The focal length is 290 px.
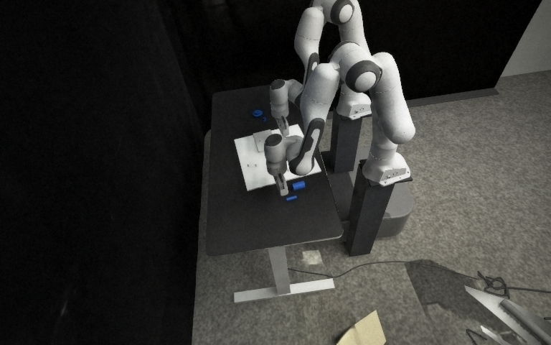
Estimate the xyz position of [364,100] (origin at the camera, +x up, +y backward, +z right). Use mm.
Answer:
(414, -1684, 513)

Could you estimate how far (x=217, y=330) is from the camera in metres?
1.769

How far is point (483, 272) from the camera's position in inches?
73.24

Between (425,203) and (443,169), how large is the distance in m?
0.404

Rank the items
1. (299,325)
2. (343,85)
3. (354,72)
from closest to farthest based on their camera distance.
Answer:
1. (354,72)
2. (343,85)
3. (299,325)

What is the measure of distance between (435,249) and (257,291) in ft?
4.037

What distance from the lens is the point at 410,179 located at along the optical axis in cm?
139.1

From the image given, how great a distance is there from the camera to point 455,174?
2380mm

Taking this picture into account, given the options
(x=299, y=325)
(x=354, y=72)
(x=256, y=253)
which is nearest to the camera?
(x=354, y=72)

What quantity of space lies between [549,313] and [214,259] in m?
2.047

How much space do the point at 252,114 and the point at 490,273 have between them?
5.924 feet

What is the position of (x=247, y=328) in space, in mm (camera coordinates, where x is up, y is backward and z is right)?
(-939, -1763, -166)

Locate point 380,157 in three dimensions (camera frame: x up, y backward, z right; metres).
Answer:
(0.065, -1.298, 0.466)

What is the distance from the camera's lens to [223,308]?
6.070 feet

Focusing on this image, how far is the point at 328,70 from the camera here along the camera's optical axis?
95.2 cm

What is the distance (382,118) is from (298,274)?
124.2 centimetres

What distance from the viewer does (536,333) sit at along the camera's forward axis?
5.231 feet

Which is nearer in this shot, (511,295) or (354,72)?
(354,72)

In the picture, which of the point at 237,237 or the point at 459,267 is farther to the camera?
the point at 459,267

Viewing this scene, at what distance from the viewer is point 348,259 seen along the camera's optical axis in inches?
78.45

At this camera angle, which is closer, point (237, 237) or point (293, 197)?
point (237, 237)

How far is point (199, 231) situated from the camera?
7.330ft

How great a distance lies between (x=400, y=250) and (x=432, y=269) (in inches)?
8.37
